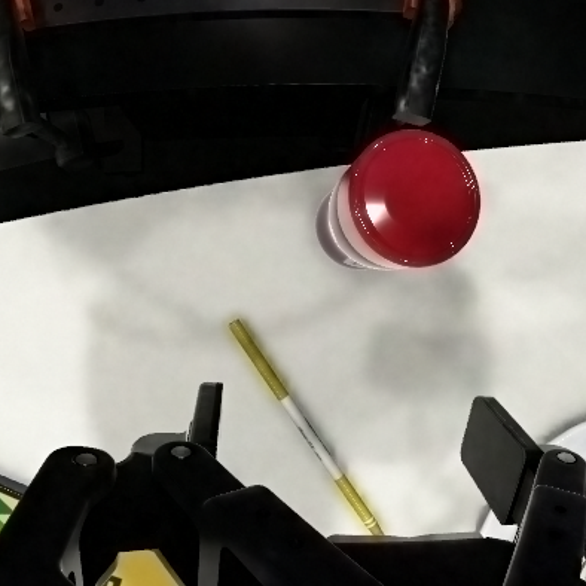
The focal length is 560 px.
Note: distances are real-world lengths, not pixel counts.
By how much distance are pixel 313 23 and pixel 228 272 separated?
15.5 cm

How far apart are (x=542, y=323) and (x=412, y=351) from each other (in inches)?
3.42

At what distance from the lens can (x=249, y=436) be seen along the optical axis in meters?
0.316

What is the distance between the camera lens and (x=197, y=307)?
12.27 inches

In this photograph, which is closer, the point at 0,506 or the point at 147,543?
the point at 147,543

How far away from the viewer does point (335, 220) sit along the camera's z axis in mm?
233

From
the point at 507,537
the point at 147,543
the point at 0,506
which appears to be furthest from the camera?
the point at 507,537

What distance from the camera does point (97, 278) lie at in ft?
1.007

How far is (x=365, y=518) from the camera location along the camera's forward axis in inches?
12.40

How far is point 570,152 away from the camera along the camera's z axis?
12.84 inches

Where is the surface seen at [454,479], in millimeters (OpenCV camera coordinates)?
(101, 114, 326)

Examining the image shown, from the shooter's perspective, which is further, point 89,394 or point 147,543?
point 89,394

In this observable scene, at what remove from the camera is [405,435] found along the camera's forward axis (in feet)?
1.059

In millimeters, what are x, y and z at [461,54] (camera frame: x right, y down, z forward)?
(105, -143, 311)

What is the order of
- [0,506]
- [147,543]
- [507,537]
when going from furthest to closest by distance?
[507,537] → [0,506] → [147,543]

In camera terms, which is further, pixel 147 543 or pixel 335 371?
pixel 335 371

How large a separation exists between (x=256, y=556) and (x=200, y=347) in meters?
0.240

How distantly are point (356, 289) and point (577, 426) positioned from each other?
0.554 ft

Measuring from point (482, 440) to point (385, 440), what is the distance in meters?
0.177

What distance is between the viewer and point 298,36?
303mm

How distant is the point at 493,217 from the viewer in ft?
1.060

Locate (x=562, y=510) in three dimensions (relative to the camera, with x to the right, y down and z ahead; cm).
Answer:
(5.1, 4.1, 9.3)

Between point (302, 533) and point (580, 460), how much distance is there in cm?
7.5
